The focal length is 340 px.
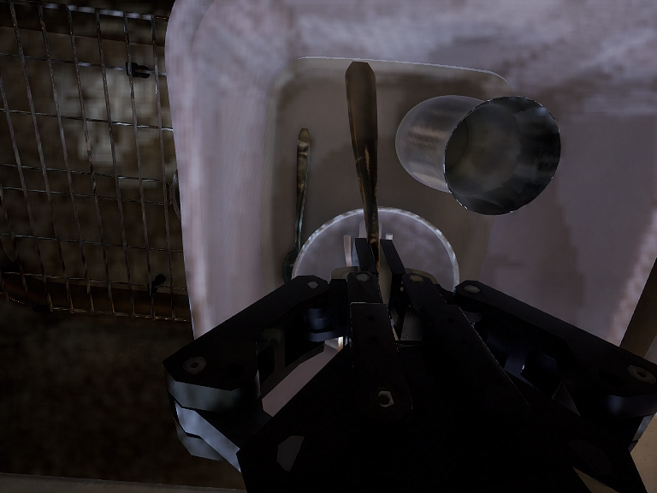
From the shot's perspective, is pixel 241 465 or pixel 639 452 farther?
pixel 639 452

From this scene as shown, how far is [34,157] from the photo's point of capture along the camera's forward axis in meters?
0.412

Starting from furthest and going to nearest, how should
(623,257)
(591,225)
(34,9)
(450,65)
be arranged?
(34,9) → (450,65) → (591,225) → (623,257)

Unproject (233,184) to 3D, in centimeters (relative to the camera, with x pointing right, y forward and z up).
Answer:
(-7.5, 26.5, 4.9)

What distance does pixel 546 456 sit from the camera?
0.069 m

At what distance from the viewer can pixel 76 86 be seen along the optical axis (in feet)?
1.256

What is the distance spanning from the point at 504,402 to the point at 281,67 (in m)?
0.312

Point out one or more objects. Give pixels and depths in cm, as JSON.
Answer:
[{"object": "container", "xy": [503, 181], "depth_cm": 27.2}, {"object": "sink grid rack", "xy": [159, 279], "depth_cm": 46.1}]

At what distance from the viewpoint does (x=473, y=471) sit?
0.066 meters

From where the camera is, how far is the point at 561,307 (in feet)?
0.929

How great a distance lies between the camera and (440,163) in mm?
243

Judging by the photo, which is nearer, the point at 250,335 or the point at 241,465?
the point at 241,465

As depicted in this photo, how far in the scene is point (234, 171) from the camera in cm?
26.5

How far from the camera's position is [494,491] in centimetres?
4.0

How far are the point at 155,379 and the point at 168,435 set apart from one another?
7.9 centimetres

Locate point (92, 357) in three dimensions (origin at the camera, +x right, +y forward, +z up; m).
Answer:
(-0.286, 0.409, -0.134)

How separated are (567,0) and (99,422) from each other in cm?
49.8

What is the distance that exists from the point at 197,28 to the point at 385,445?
0.671ft
